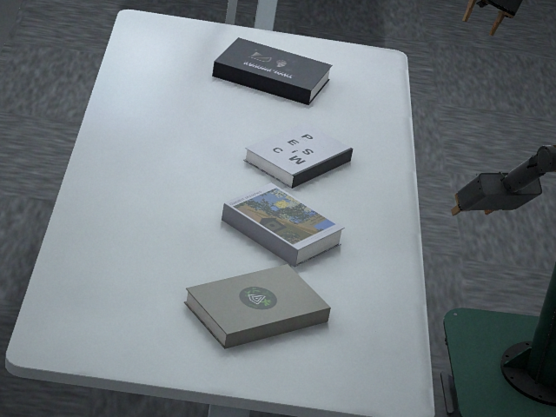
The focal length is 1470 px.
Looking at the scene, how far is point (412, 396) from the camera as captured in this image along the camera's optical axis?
2.77m

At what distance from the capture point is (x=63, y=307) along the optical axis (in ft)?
9.32

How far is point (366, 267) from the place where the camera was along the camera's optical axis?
311.7 cm

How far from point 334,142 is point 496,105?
2.12m

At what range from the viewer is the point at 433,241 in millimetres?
4606

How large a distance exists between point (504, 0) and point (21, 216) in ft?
5.34

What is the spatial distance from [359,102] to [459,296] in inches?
34.11

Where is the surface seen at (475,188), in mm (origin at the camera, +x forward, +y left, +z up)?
(2886, -388, 38)

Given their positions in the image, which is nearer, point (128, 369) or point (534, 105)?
point (128, 369)

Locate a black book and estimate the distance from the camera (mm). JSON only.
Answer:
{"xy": [256, 67], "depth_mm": 3748}

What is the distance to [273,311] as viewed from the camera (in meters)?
2.87

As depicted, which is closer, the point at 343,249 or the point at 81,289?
the point at 81,289

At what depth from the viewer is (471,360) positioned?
367.4cm

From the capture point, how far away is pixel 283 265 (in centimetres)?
301.1

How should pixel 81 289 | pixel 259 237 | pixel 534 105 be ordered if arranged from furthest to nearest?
pixel 534 105, pixel 259 237, pixel 81 289

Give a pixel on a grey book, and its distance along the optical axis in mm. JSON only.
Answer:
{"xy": [234, 301], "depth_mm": 2877}

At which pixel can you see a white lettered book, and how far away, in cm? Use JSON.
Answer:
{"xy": [281, 153], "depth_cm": 340.7}

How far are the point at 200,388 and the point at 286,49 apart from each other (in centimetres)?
149.3

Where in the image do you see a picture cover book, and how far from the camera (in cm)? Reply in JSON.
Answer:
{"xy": [295, 246], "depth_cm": 306.3}

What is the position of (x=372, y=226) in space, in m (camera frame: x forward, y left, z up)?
(3.261, -0.209, -0.039)

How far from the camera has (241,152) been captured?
3.45 meters
